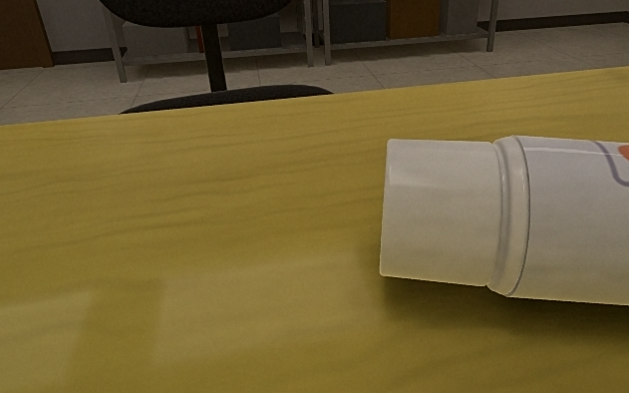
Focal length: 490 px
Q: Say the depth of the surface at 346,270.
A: about 3.8 inches
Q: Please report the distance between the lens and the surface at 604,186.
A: about 2.8 inches
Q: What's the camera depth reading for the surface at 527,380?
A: about 2.9 inches
